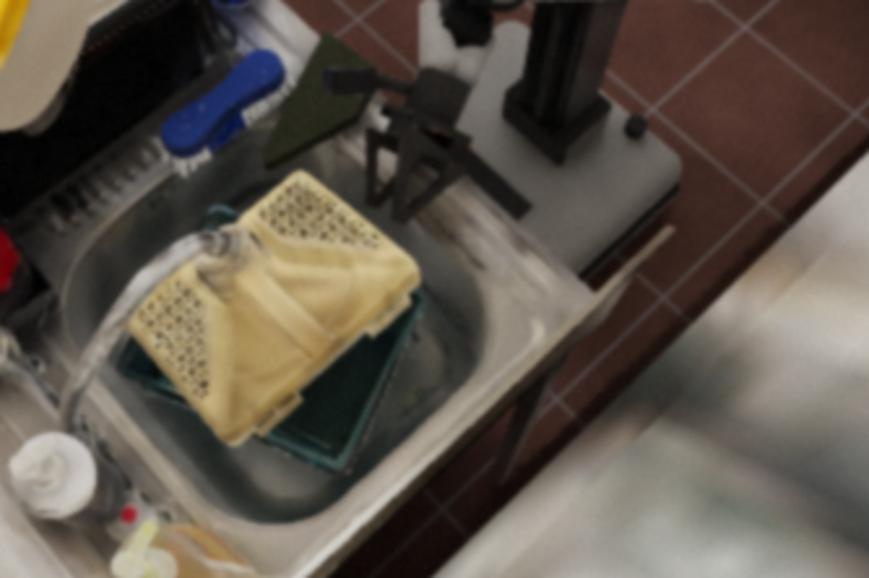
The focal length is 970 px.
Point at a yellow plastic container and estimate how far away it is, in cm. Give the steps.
Pixel: (284, 272)
Endpoints: (177, 389), (366, 220)
Apparent size = √((366 - 177)² + (389 - 220)²) = 254 px
Physical size ≈ 24.6 cm
Depth = focal length · physical size / apparent size = 970 · 24.6 / 254 = 93.9 cm
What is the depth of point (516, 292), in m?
0.983
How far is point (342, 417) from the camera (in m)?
1.074
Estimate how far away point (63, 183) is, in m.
1.033
